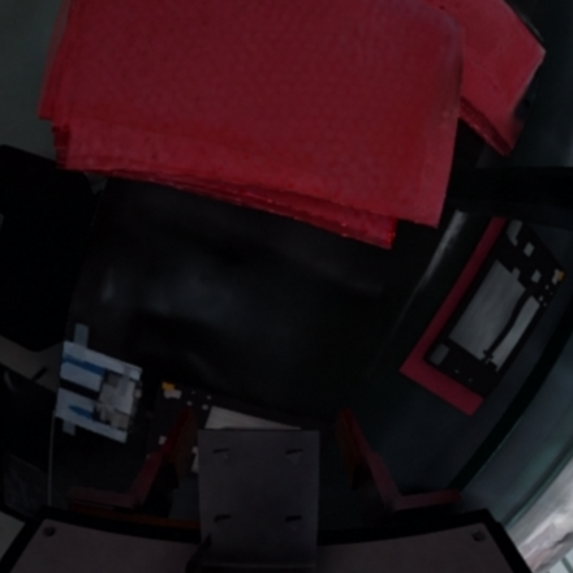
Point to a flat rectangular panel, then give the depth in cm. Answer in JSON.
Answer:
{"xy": [451, 350], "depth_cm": 43.4}

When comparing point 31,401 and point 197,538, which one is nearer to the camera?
point 197,538

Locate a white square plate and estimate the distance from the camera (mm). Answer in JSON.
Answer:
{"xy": [108, 405], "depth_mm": 401}

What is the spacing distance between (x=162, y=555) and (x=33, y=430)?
0.82 m

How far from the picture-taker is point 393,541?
0.07 meters

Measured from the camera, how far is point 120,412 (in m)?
0.41

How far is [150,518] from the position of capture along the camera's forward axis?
8.0 cm

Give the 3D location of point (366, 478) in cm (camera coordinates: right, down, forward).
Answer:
(3.2, 7.3, 11.7)

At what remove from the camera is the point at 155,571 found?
0.06m

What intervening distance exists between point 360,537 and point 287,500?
2.7 centimetres

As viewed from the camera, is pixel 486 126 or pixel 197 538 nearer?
pixel 197 538

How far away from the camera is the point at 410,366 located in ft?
1.44

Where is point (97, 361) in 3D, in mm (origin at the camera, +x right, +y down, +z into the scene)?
(-241, 89, 385)

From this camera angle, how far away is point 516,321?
1.430 feet

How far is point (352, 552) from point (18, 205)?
98.2 centimetres

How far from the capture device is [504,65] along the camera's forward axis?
0.31m

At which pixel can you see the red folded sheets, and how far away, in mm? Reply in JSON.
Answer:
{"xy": [298, 86], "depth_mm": 214}

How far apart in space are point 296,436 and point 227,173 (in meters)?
0.20

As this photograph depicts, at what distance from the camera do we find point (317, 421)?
0.44m

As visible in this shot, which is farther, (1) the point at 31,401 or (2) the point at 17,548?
(1) the point at 31,401
